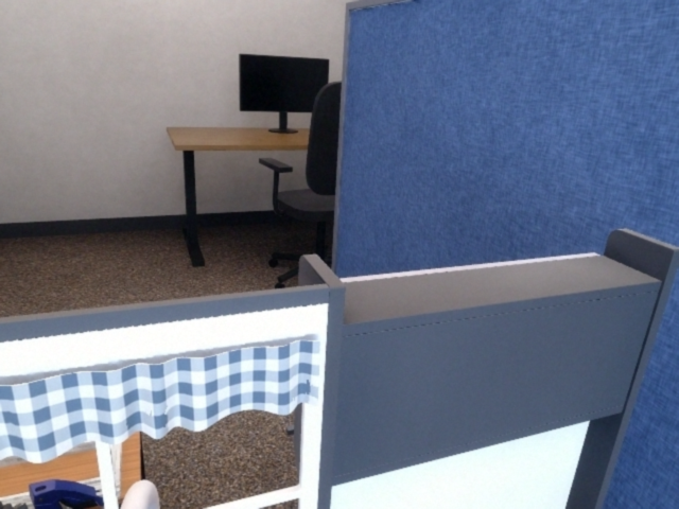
From where the camera stands, is pixel (594,177) or pixel (530,238) closer?
pixel (594,177)
From where the camera stands, is pixel (492,60) or pixel (633,398) closer?
pixel (633,398)
From where the camera stands, is pixel (505,24) or pixel (645,108) closer?
pixel (645,108)
Range to pixel (511,16), in mm? Digits only.
766
How far apart, point to point, are pixel (530,238) and pixel (505,24), in mm? Digits only.
329
